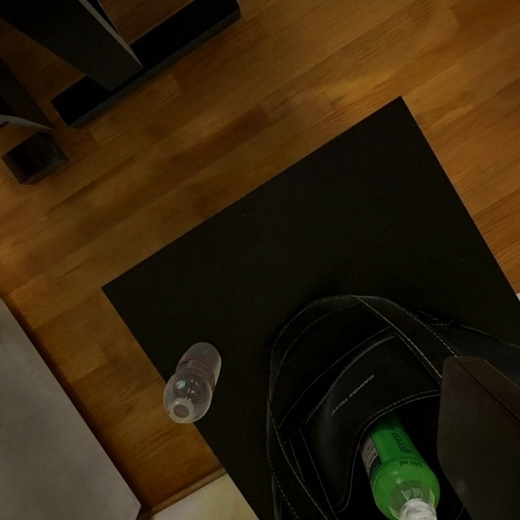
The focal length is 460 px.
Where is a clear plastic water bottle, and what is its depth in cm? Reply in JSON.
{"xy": [187, 402], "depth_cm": 56.5}
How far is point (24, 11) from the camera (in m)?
0.604
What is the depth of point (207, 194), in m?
1.160
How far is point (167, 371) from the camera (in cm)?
75.6
